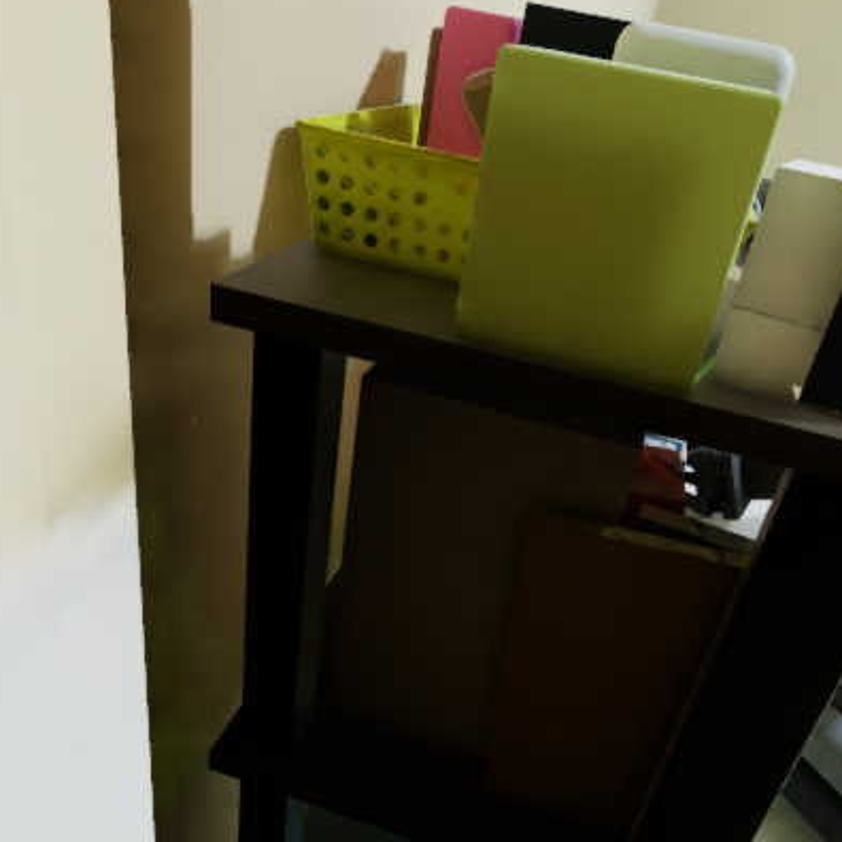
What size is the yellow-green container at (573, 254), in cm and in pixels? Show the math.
True size ≈ 12.9 cm
Edge pixels: (583, 367), (643, 68)
Size in the image = √((643 − 583)² + (367 − 68)²) = 305 px
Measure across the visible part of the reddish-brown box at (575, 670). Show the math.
True size ≈ 11.8 cm
Edge pixels: (506, 655), (688, 696)
Size in the image = √((688 − 506)² + (696 − 655)²) = 187 px
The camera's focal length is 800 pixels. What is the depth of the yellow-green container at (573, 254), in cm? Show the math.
Distance from the camera = focal length × true size / size in the image = 800 × 12.9 / 305 = 33.8 cm
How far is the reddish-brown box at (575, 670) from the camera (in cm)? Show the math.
Distance from the camera = focal length × true size / size in the image = 800 × 11.8 / 187 = 50.5 cm
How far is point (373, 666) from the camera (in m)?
0.60
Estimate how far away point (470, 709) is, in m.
0.59
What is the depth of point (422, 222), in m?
0.46
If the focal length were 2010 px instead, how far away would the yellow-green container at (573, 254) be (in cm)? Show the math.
Distance from the camera = focal length × true size / size in the image = 2010 × 12.9 / 305 = 85.0 cm
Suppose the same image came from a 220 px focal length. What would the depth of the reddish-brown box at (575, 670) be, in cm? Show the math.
Distance from the camera = focal length × true size / size in the image = 220 × 11.8 / 187 = 13.9 cm
